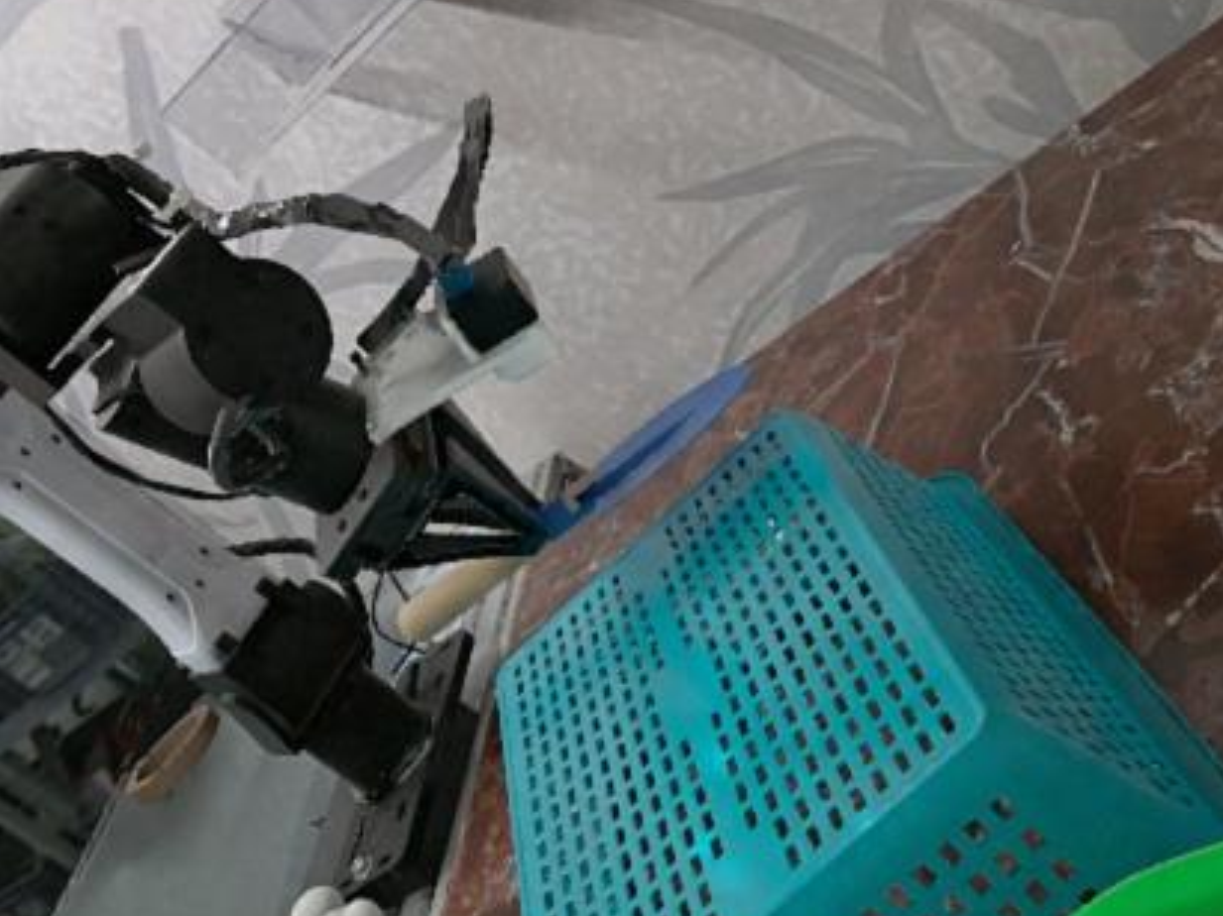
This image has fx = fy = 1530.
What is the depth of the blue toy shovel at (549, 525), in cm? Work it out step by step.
Actual size ≈ 20.9 cm
Edge pixels: (404, 635), (752, 372)
Size in the image = √((752 − 404)² + (635 − 372)²) = 436 px
Depth = focal length × actual size ÷ size in the image = 1530 × 20.9 ÷ 436 = 73.3 cm
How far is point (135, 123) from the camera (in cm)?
108.1
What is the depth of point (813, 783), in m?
0.497
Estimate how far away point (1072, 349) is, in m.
0.761
